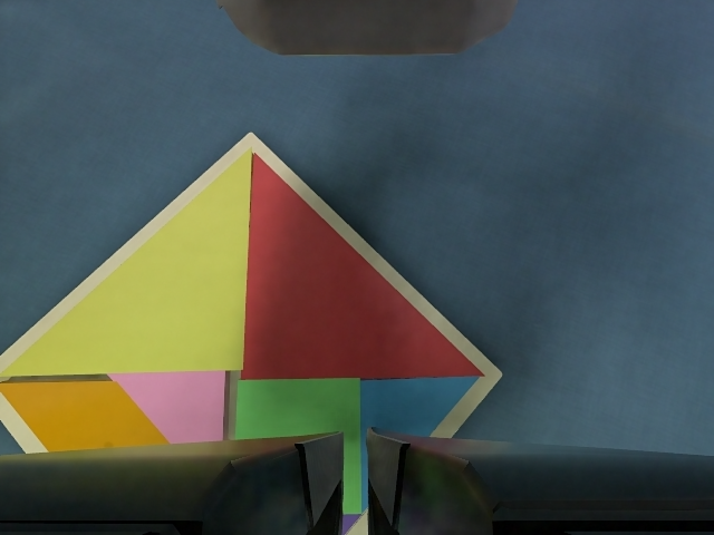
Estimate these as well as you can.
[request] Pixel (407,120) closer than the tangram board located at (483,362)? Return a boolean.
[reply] False
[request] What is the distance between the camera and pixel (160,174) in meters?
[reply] 0.112
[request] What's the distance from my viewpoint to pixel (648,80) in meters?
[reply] 0.120
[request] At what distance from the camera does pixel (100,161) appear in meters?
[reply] 0.112
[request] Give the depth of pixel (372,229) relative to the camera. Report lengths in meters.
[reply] 0.109
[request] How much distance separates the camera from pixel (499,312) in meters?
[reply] 0.104
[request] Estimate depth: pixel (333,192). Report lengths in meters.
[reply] 0.111
